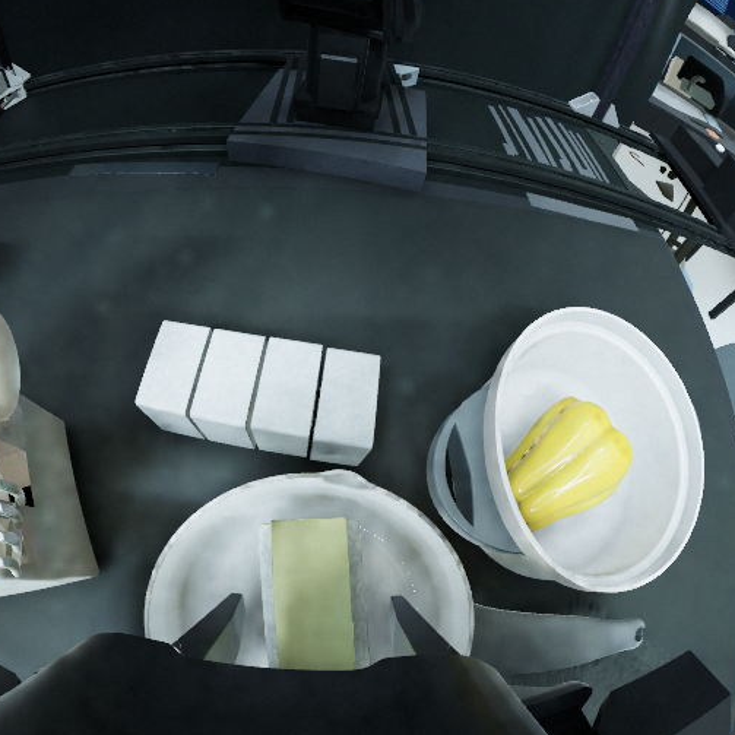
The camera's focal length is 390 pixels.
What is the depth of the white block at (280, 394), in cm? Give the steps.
Real size ≈ 2.1 cm
Endpoints: (257, 391), (315, 401)
Apparent size = √((315 - 257)² + (401 - 391)²) = 59 px
Distance = focal length × real size / apparent size = 390 × 2.1 / 59 = 13.9 cm
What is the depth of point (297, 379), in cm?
14.3
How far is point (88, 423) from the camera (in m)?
0.16
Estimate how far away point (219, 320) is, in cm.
19.6
